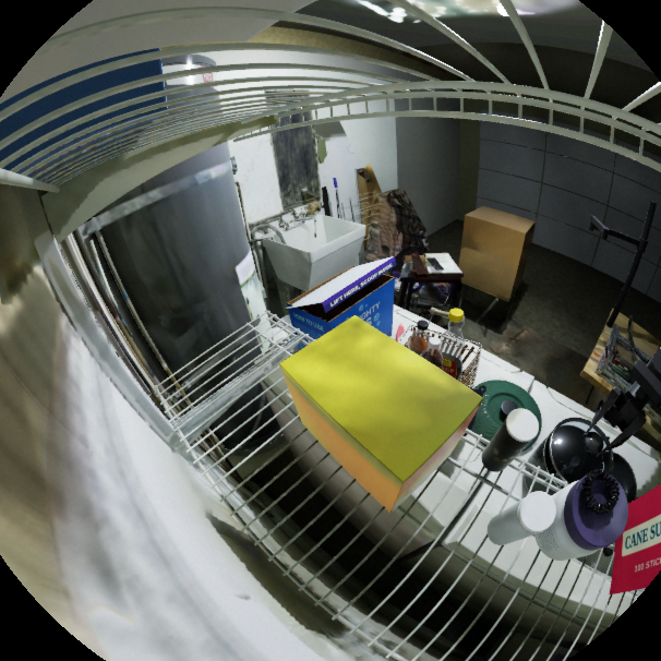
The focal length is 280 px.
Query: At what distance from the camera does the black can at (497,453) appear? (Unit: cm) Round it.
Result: Approximately 26 centimeters
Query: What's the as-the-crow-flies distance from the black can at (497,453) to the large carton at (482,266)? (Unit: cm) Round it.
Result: Approximately 194 centimeters
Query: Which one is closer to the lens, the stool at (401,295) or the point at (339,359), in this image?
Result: The point at (339,359)
